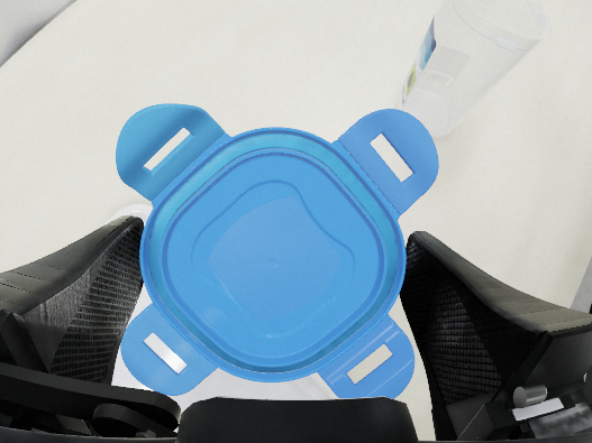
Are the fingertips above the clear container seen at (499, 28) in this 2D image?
no
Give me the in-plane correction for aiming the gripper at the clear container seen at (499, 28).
right: 14.0 cm, up: 8.0 cm
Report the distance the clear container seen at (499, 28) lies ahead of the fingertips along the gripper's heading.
11.3 cm
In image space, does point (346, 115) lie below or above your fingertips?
above
